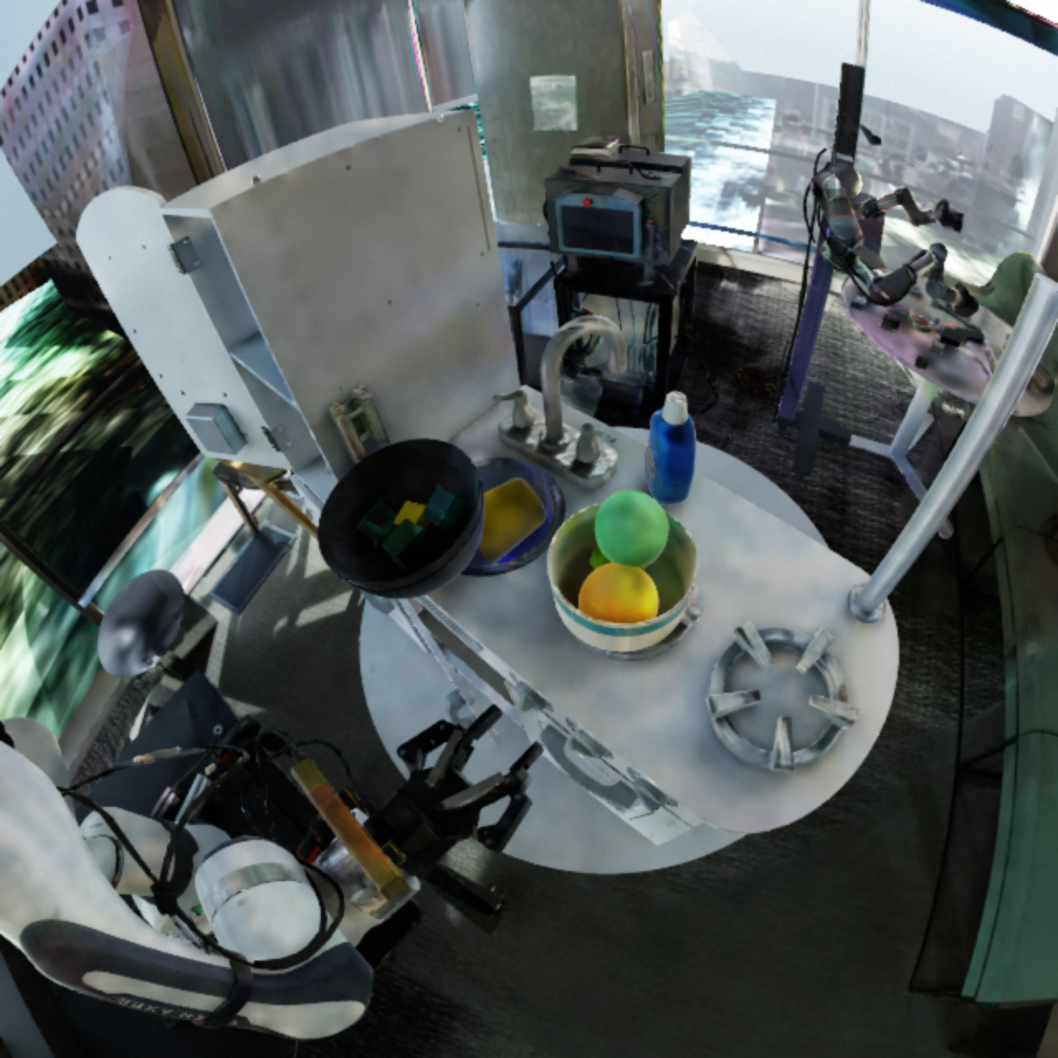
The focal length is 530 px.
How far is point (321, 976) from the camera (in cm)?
23.8
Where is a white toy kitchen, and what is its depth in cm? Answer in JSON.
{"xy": [316, 250], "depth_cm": 39.3}
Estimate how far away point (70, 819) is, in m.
0.186
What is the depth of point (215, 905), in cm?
27.4
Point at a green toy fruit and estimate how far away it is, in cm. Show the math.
Position in the image: (619, 528)
Opposite edges: (624, 565), (639, 491)
Size in the image = √((639 − 624)² + (565 − 491)²) = 76 px
Physical size ≈ 6.0 cm
Depth = focal length × physical size ÷ size in the image = 530 × 6.0 ÷ 76 = 41.8 cm
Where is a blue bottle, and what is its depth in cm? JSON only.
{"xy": [671, 467], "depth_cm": 50.4}
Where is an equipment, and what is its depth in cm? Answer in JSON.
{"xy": [609, 260], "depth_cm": 178.7}
